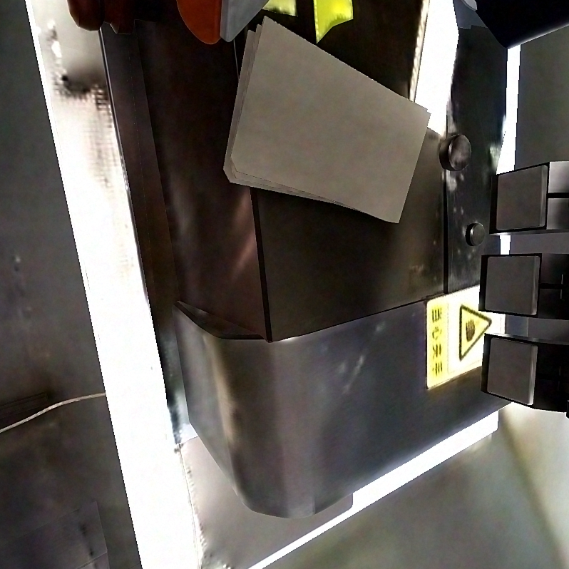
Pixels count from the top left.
Give me the depth of the spot at pixel (249, 413). Tell me briefly.
I'd estimate 21.8 cm.
Can you tell how far the spot at pixel (217, 205) is from the camera? Tell me briefly.
21.6 cm or so.
Estimate the distance between the camera and the spot at pixel (331, 177). Tell me briefly.
19.1 cm.
Checking: how far is the spot at pixel (331, 185) from the spot at pixel (331, 177)? Tell me briefly.
Looks like 0.4 cm.
10 cm: is the spot at pixel (529, 219) farther than that from the camera? Write 1 for yes and 0 for no.
1
Tell me the distance from the camera to the spot at pixel (331, 185). Tell me briefly.
19.2 cm.
